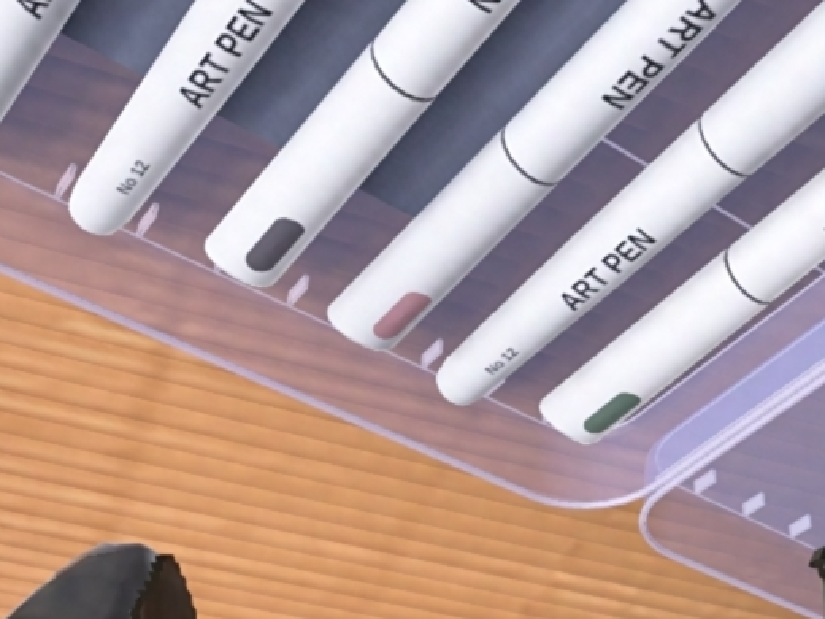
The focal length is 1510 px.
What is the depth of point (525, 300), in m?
0.26
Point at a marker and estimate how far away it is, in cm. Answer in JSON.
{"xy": [695, 169], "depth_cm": 23.4}
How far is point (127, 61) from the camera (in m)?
0.23
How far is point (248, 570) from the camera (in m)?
0.35
